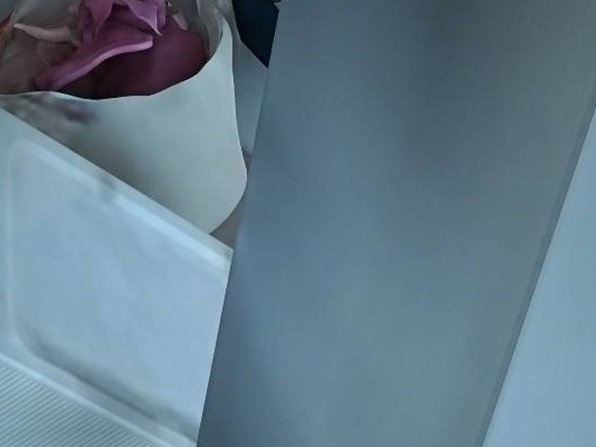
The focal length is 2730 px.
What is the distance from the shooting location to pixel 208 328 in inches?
97.04

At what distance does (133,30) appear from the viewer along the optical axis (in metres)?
2.787

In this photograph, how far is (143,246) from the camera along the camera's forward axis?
2445mm

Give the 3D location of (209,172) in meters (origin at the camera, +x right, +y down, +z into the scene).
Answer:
(-0.088, -0.050, 2.723)

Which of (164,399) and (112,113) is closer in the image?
(164,399)

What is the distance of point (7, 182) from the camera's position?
231.7 centimetres

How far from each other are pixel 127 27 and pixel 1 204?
1.776 feet

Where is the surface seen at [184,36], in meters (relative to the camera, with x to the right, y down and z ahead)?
(-0.117, -0.192, 2.795)

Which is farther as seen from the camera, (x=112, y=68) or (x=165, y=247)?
(x=112, y=68)

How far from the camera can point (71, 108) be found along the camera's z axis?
2.634m

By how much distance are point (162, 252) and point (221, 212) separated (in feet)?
0.966

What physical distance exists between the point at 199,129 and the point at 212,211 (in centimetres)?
9.1

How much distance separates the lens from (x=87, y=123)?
263.4cm

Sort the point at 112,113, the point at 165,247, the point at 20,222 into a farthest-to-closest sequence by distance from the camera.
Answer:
1. the point at 112,113
2. the point at 165,247
3. the point at 20,222

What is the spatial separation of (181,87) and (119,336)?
409mm

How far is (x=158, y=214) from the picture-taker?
2478 mm

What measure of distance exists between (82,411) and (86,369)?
0.040m

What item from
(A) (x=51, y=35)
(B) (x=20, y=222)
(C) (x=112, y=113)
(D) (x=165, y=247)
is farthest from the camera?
(A) (x=51, y=35)

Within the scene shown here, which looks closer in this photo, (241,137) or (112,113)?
(112,113)

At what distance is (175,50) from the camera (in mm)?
2783

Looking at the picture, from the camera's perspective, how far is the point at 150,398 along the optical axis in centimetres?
234.4

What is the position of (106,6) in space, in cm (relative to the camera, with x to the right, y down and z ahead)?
(-19.6, -22.2, 278.6)

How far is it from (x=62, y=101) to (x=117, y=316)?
0.345 metres
